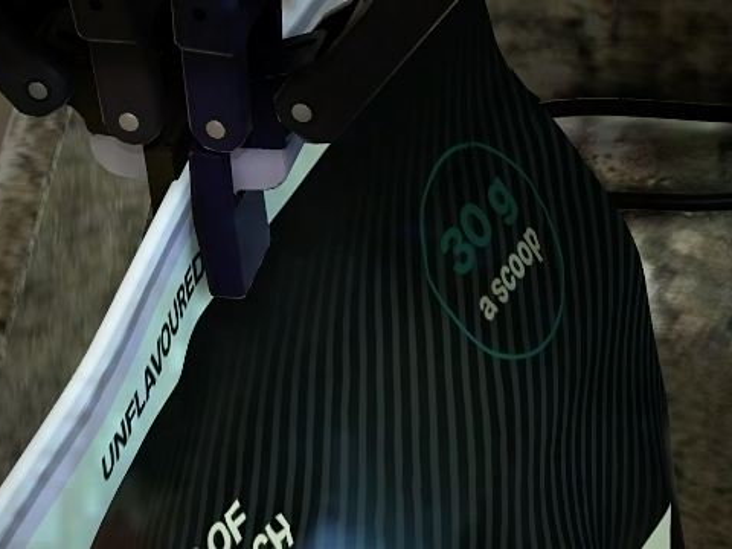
Prompt: Hey, which is nearer the camera, the spot at pixel (529, 360) or the spot at pixel (67, 339)?
Response: the spot at pixel (529, 360)

Prompt: Looking at this photo, what's the depth of the spot at pixel (174, 23) (cm)?
Response: approx. 63.2 cm

Prompt: Which one is deeper in the image, the spot at pixel (494, 327) or the spot at pixel (41, 349)?
Response: the spot at pixel (41, 349)

Prompt: How far off is the spot at pixel (720, 176) from whoever took this picture (cm)?
Response: approx. 118.0 cm

Prompt: quick q: the spot at pixel (20, 438) under 60 cm from the cam? Return a boolean.
Response: false

Prompt: Can you estimate how far the spot at pixel (20, 438) is from the spot at pixel (174, 23) (cm)?
Response: approx. 38.7 cm

